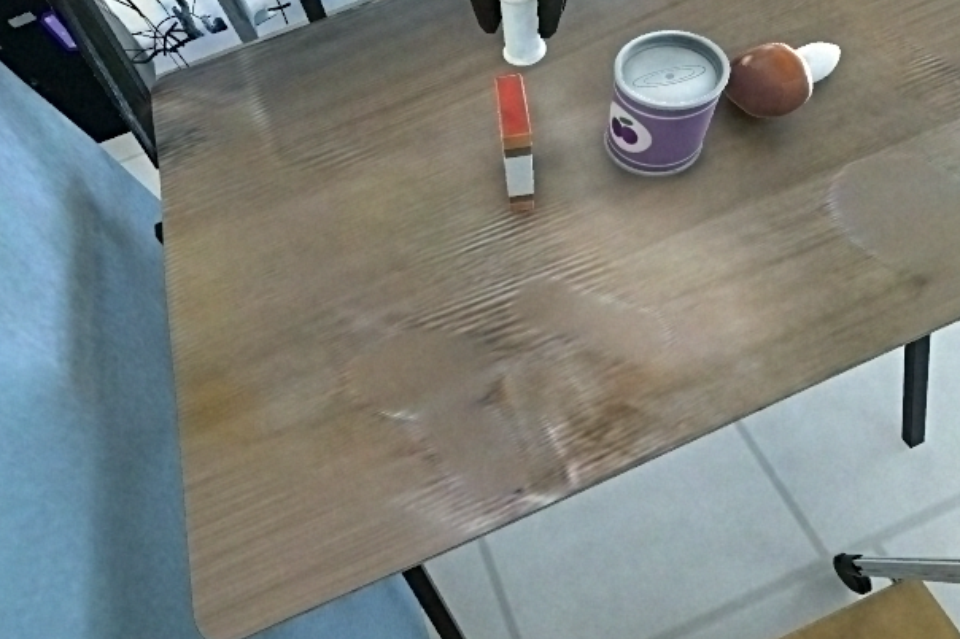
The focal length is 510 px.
check: width of the round can at pixel (666, 83) < 4.5 centimeters? Return a boolean.
Answer:
False
Tell me how far into the scene the mushroom at pixel (757, 80) sits, measured from the camera. A rough figure will do.
Answer:
Roughly 32 centimeters
